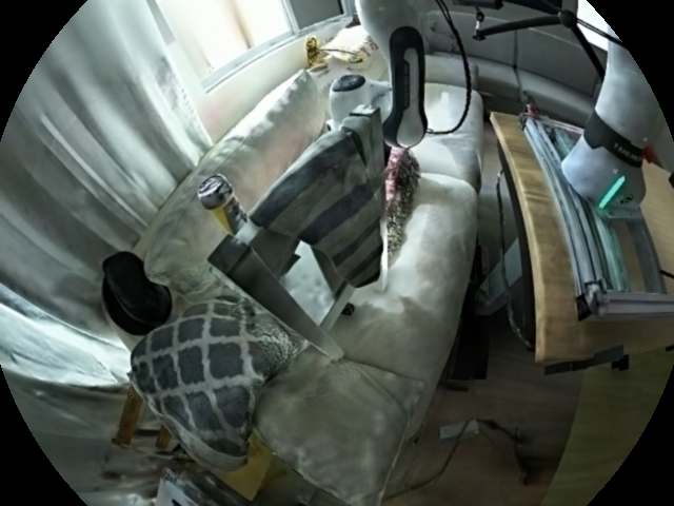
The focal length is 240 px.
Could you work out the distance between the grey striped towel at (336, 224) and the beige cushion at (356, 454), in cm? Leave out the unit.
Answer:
38.6
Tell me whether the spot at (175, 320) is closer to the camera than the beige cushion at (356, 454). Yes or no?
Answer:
No
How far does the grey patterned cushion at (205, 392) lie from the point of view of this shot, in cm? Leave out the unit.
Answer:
35.8
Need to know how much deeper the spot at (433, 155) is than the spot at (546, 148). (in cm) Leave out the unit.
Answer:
58.6
